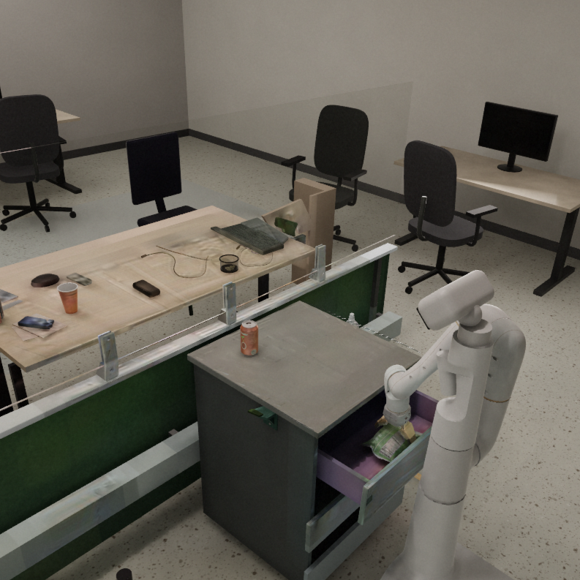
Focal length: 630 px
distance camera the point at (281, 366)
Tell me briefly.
229 cm, roughly.
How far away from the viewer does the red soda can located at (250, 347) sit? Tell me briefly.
Its depth is about 233 cm.
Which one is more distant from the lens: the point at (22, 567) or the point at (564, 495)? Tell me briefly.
That would be the point at (564, 495).
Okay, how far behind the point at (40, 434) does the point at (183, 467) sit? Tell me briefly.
39 cm more distance.
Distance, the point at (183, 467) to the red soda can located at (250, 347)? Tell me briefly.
The distance is about 64 cm.
